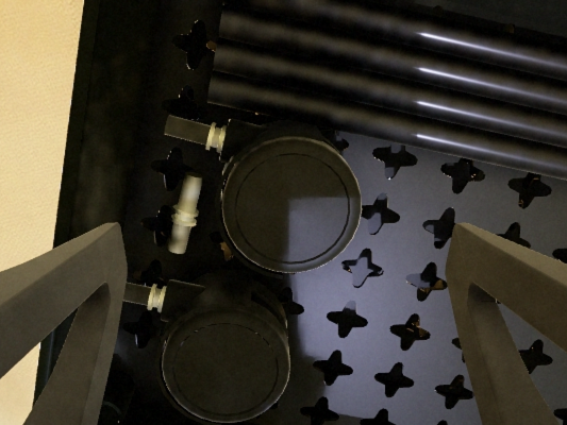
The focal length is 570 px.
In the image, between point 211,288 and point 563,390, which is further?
point 563,390

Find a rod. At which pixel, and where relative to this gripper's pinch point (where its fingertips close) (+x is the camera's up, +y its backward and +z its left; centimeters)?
(446, 30), offset (6.6, -5.2, -5.1)

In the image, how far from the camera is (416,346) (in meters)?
0.226

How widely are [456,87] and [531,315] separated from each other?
11.4 cm

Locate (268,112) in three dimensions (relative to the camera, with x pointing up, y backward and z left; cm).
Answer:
(3.4, -18.9, 0.5)

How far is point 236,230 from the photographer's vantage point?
0.175 m

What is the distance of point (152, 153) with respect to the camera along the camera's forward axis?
0.201 metres

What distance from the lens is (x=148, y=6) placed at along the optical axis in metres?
0.175

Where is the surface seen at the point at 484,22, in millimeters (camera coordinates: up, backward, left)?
(64, -192, -68)

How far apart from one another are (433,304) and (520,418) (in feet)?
0.384

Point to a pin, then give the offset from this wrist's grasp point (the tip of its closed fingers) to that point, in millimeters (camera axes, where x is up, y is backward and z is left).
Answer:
(180, 234), offset (0, -72, 38)

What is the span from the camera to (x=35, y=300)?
83mm

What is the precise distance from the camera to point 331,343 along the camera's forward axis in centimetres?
22.5

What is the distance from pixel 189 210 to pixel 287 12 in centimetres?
7.5

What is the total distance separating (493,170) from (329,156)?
0.072m

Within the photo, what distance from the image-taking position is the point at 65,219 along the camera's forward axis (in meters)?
0.152

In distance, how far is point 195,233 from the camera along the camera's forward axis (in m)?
0.210

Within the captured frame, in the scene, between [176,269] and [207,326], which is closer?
[207,326]

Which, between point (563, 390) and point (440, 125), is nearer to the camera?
point (440, 125)

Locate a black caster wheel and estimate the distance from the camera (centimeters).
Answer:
(236, 326), 18.5 centimeters
